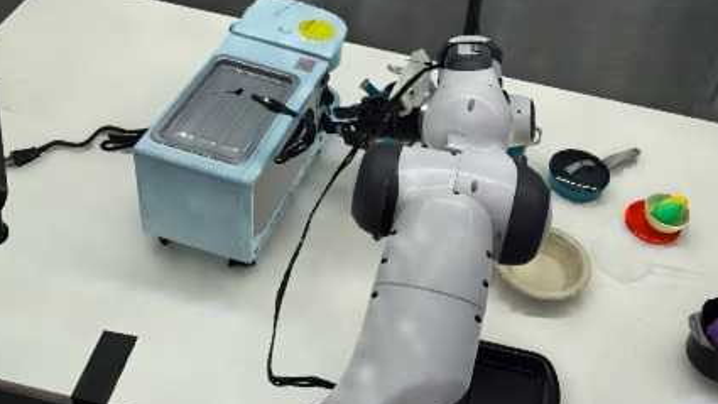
3D distance between the light blue toaster oven at pixel 176,207 and point 249,124 = 0.16 meters
depth reading for the light blue toaster oven at pixel 176,207 = 1.37 meters
camera range to the cookware at pixel 575,176 = 1.58 meters
depth margin point 313,163 over point 249,124 = 0.24 meters
